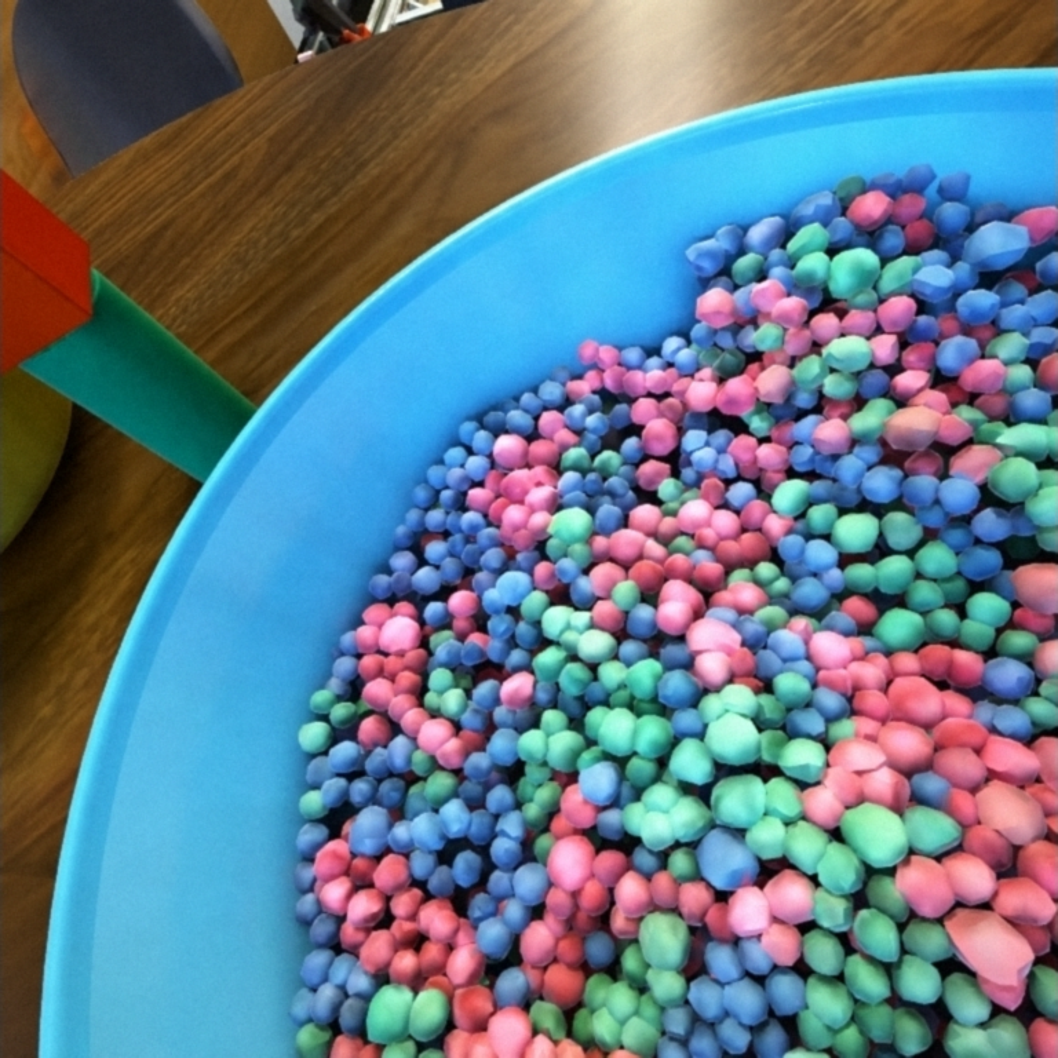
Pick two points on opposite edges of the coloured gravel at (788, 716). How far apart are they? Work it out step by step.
Physical span ≈ 2.6 cm
Opposite edges: (775, 817), (802, 618)
Apparent span = √((802 - 775)² + (817 - 618)²) = 201 px
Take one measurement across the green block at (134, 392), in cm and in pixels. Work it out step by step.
Physical span ≈ 2.8 cm
Opposite edges: (111, 424), (176, 338)
Apparent span = √((176 - 111)² + (424 - 338)²) = 108 px
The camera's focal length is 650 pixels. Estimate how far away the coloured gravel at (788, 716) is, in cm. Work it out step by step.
Distance = focal length · physical span / apparent span = 650 · 2.6 / 201 = 8.4 cm
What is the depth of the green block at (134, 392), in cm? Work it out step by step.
Distance = focal length · physical span / apparent span = 650 · 2.8 / 108 = 16.9 cm
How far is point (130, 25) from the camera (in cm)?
128.5
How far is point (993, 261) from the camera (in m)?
0.09
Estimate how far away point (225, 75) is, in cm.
117.5
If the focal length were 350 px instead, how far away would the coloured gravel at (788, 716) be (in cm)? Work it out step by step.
Distance = focal length · physical span / apparent span = 350 · 2.6 / 201 = 4.5 cm
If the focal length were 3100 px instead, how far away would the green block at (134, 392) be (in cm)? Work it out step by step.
Distance = focal length · physical span / apparent span = 3100 · 2.8 / 108 = 80.4 cm
